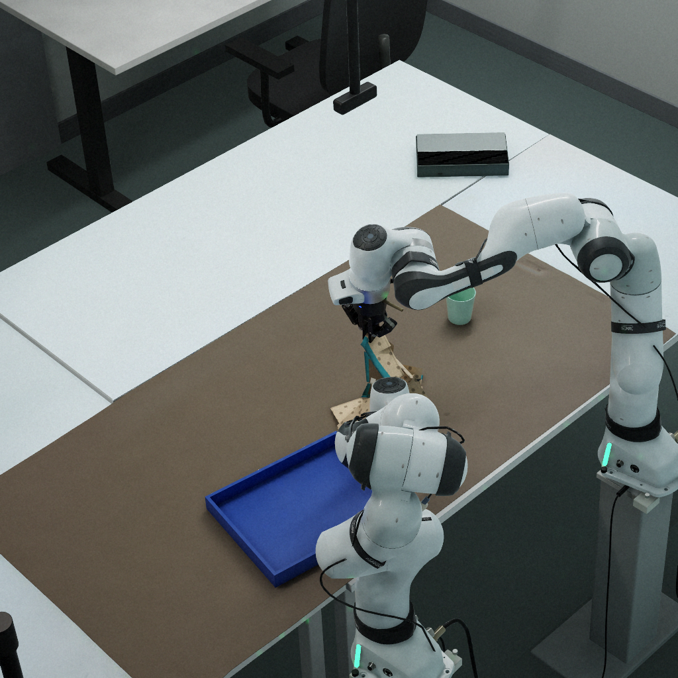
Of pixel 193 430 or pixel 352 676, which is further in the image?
pixel 193 430

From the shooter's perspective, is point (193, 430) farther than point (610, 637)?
No

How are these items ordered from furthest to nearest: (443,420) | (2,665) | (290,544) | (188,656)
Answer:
(443,420) > (290,544) > (188,656) > (2,665)

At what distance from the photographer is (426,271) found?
10.764ft

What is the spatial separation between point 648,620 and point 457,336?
0.884 metres

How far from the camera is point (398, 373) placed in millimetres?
3611

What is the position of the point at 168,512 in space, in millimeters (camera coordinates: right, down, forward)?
(-383, 388, 3587)

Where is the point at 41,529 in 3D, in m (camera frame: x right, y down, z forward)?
(-0.663, 0.424, 3.561)

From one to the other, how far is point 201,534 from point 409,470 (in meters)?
0.832

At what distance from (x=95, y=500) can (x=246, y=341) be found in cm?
62.6

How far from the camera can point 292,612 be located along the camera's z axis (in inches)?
132.07

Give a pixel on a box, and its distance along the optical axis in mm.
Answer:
(479, 152), 4550 mm

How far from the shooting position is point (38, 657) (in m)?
3.291

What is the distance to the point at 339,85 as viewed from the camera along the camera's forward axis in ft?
17.022

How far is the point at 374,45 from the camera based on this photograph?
5196mm

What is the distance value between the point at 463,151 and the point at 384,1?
79.0 centimetres

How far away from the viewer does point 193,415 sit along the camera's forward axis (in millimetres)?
3826

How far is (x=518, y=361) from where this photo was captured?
3929 millimetres
